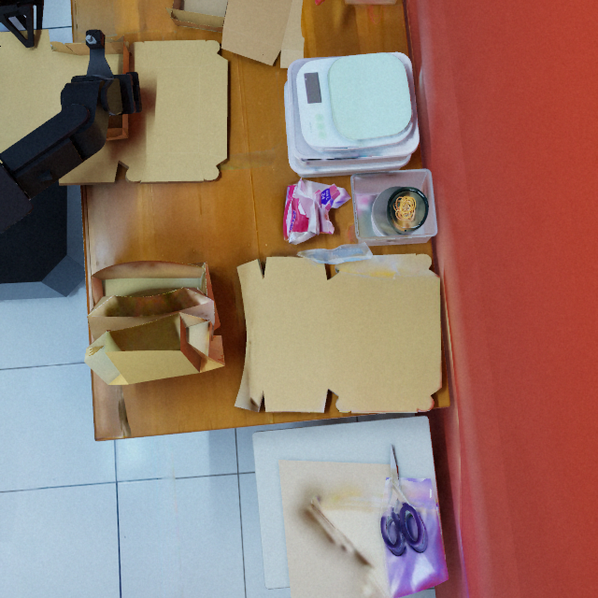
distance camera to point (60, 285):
2.2 meters.
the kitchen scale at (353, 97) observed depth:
1.4 meters.
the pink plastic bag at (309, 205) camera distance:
1.5 meters.
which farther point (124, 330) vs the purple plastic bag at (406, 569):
The purple plastic bag at (406, 569).
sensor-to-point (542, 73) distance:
0.8 meters.
